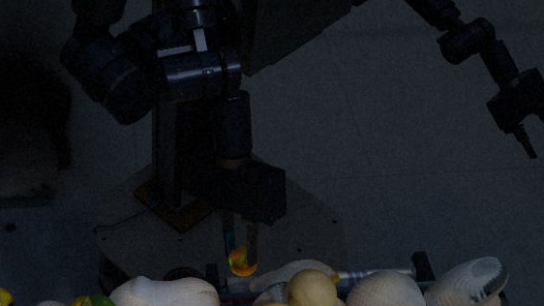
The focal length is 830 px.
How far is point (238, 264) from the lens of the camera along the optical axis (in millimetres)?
1297

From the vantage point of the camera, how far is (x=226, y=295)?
4.741 feet

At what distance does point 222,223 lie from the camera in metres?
1.29

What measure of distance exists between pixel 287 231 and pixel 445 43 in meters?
0.59

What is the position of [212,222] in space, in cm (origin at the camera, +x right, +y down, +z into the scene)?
(-15.4, 17.8, 213.4)

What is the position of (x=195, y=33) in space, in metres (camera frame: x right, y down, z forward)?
(-0.106, -0.164, 1.147)

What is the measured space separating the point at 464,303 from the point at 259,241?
827 millimetres

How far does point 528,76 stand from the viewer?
80.44 inches

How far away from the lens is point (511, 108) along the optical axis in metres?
1.99

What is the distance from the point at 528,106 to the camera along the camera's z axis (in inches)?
79.53

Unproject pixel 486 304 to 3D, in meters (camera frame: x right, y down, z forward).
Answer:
(0.346, 0.249, 1.402)

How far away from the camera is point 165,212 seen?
2120mm

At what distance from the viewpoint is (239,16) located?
1376 millimetres

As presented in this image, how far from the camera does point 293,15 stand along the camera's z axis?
59.11 inches
